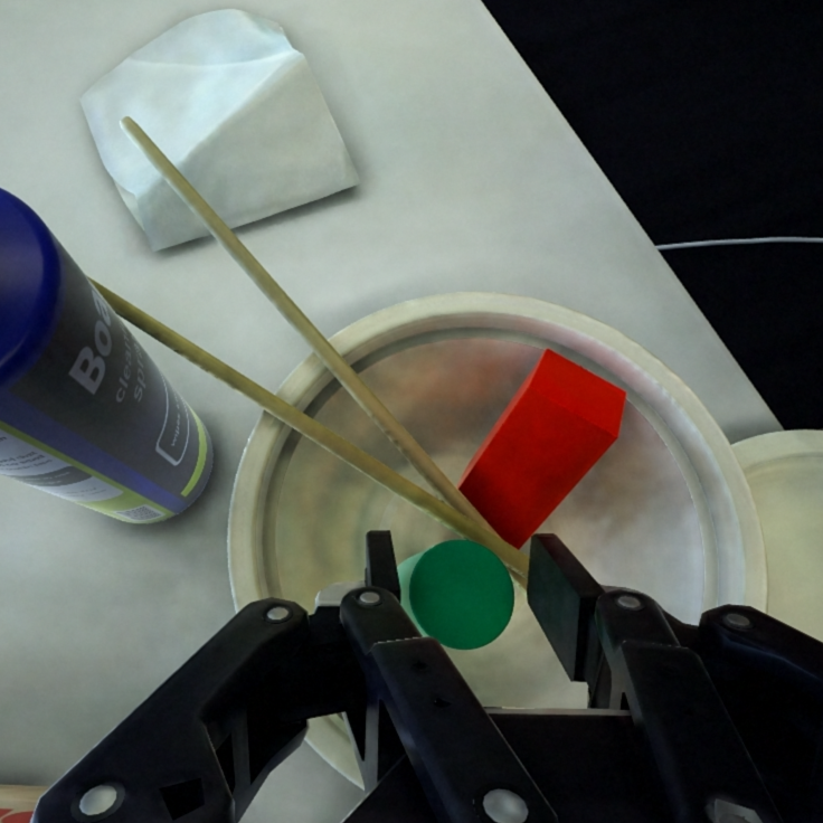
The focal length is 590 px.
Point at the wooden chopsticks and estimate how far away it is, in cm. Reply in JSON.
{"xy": [440, 481], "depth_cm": 19.1}
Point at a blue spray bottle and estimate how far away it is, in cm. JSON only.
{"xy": [9, 323], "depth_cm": 10.2}
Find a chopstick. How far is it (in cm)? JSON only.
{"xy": [202, 357], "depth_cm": 17.0}
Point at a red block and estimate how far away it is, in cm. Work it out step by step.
Location: (532, 460)
Edges: (497, 420), (582, 478)
Span in pixels = sqrt((582 - 497)^2 + (478 - 420)^2) = 103 px
Real span: about 3.3 cm
Distance from the camera = focal length * real span / span in pixels = 590 * 3.3 / 103 = 18.9 cm
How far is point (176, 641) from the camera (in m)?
0.217
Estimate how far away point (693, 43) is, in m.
1.289
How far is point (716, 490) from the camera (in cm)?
17.7
